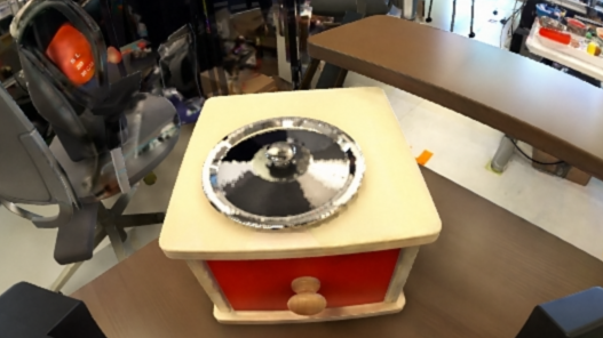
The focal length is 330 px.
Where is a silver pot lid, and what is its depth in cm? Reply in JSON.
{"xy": [276, 162], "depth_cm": 18.8}
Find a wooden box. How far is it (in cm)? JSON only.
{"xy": [410, 217], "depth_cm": 16.1}
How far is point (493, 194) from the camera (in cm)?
121.1
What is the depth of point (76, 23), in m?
0.581
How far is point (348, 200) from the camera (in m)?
0.167
